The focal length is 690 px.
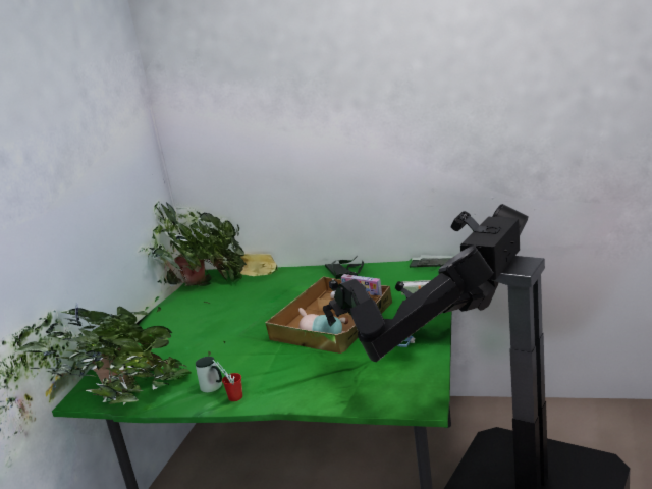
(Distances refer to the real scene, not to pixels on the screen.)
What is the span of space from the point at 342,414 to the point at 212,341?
0.804m

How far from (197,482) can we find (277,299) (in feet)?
3.182

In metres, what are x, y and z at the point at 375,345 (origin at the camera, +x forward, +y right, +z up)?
(2.029, 0.145, -0.297)

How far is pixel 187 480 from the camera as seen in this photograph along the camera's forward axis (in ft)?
10.844

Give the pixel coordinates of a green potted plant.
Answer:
(119, 343)

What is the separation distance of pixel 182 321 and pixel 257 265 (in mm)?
575

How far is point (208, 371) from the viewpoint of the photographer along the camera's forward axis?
2.505 metres

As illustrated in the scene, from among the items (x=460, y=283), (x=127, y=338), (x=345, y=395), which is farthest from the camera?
(x=127, y=338)

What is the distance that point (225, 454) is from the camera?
11.305 ft

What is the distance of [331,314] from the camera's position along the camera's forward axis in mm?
2408

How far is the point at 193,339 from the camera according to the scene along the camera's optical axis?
2919 millimetres

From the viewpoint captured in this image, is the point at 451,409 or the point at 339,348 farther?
the point at 451,409

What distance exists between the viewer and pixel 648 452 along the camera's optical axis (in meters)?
3.045

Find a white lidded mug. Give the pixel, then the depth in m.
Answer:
(213, 381), 2.521 m

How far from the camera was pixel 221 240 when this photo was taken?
3.385 metres

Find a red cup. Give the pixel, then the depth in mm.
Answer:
(231, 392), 2437 mm

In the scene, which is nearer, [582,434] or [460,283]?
[460,283]

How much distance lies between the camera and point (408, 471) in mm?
3151

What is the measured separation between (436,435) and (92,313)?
172.6cm

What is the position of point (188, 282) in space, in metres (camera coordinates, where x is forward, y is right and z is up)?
(3.442, -0.682, -0.190)
